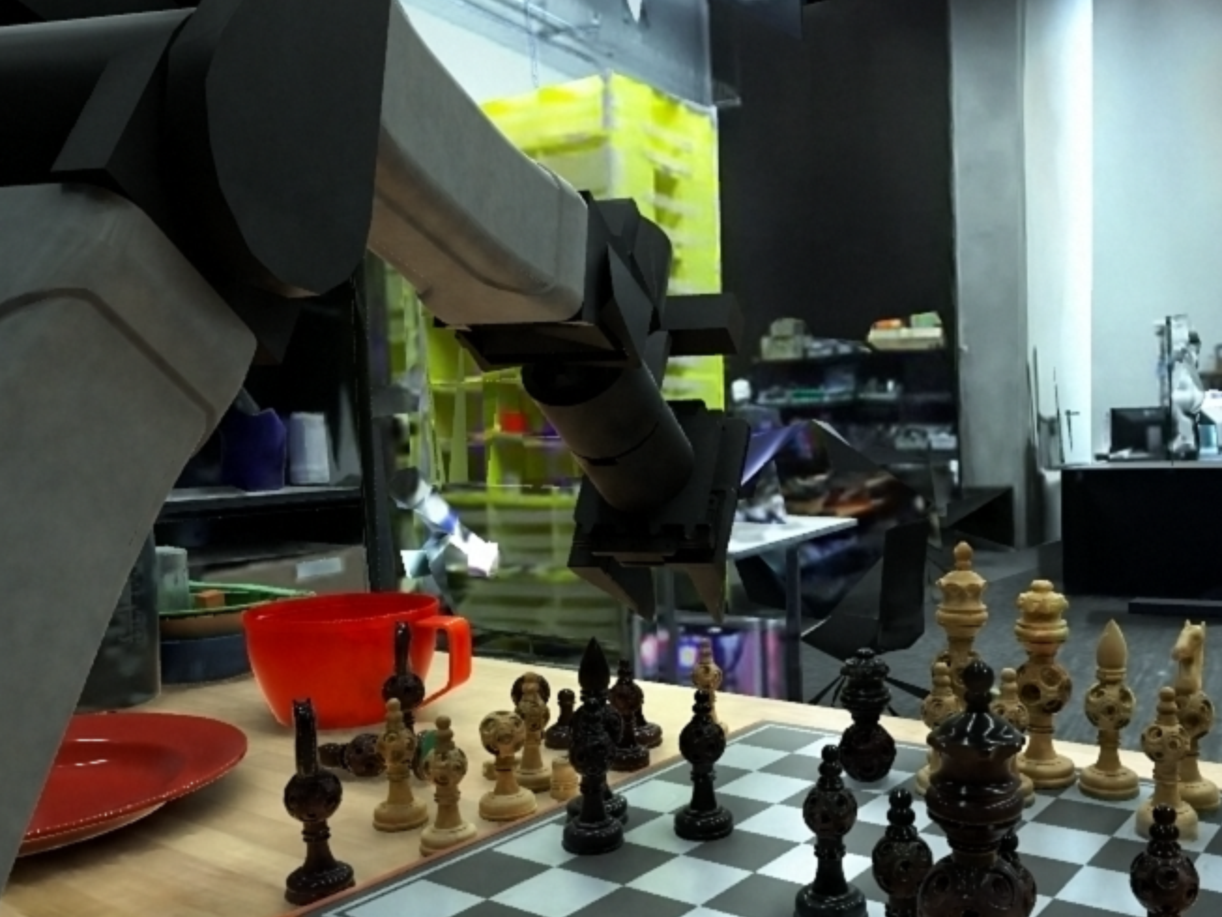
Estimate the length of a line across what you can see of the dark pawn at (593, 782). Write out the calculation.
Real size: about 7.0 cm
Opposite edges: (593, 698), (593, 854)
Apparent size = 854 - 698 = 156 px
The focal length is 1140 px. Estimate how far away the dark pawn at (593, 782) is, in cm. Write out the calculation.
Depth = focal length * real size / apparent size = 1140 * 7.0 / 156 = 51.2 cm
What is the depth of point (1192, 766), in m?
0.557
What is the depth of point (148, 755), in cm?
72.0
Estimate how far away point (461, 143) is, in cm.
38.1
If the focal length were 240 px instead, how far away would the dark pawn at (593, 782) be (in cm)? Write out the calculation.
Depth = focal length * real size / apparent size = 240 * 7.0 / 156 = 10.8 cm
